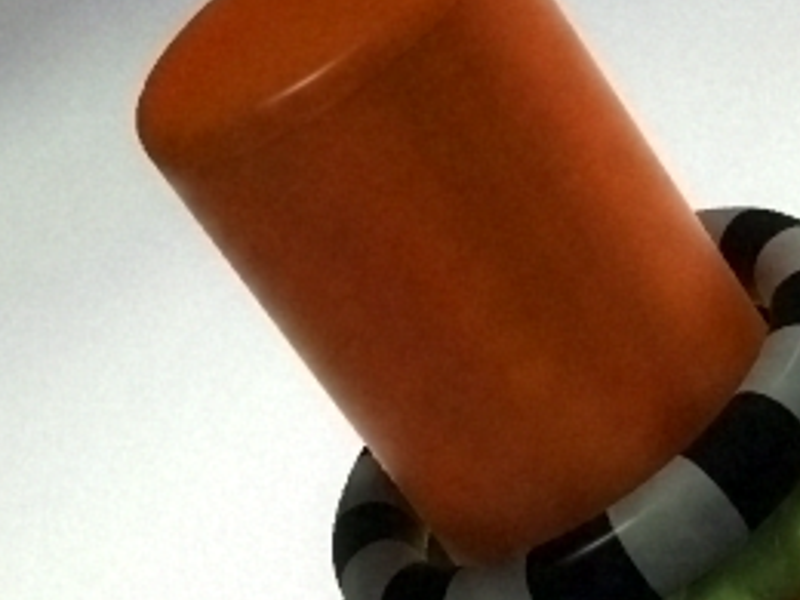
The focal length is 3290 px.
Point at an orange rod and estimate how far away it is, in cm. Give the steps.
Position in the image: (407, 146)
Edge pixels: (283, 334), (624, 106)
Apparent size = √((624 - 283)² + (334 - 106)²) = 410 px
Physical size ≈ 3.8 cm
Distance = focal length × physical size / apparent size = 3290 × 3.8 / 410 = 30.5 cm
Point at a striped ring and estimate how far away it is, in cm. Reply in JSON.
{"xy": [576, 570], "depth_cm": 29.9}
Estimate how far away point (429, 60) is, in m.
0.287
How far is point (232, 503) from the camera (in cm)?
67.7
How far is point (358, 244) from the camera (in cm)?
29.3
